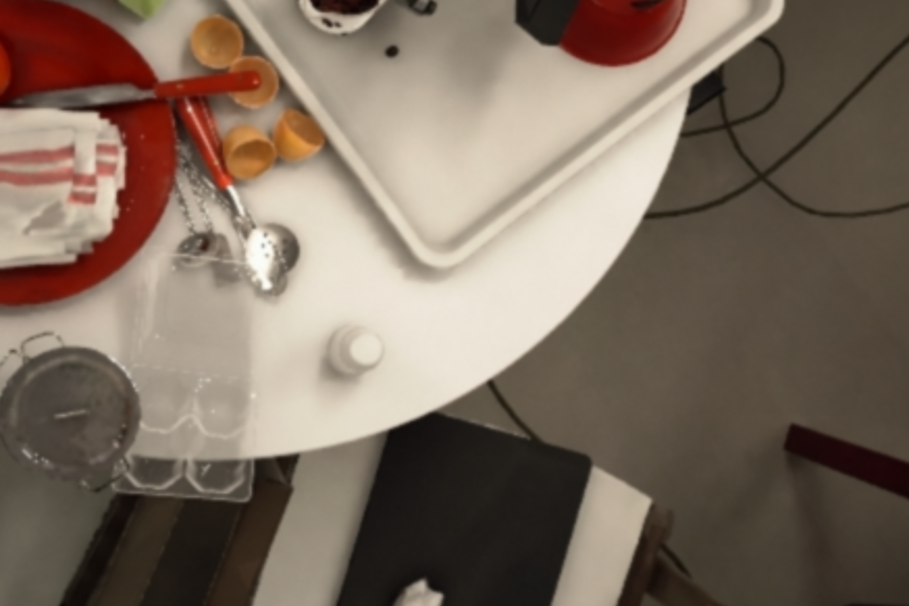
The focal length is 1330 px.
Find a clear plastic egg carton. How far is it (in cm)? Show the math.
Pixel: (184, 309)
Edges: (181, 495), (210, 252)
Size in the image = √((210 − 181)² + (495 − 252)²) = 245 px
Actual size ≈ 20.0 cm
Depth = focal length × actual size ÷ size in the image = 1330 × 20.0 ÷ 245 = 108.6 cm
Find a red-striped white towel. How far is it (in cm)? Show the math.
Pixel: (13, 186)
Edges: (8, 133), (19, 266)
Size in the image = √((19 − 8)² + (266 − 133)²) = 133 px
Actual size ≈ 10.6 cm
Depth = focal length × actual size ÷ size in the image = 1330 × 10.6 ÷ 133 = 106.0 cm
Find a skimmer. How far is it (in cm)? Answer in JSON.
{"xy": [252, 242], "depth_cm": 116.0}
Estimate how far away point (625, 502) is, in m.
1.579
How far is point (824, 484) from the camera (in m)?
2.092
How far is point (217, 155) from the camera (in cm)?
114.6
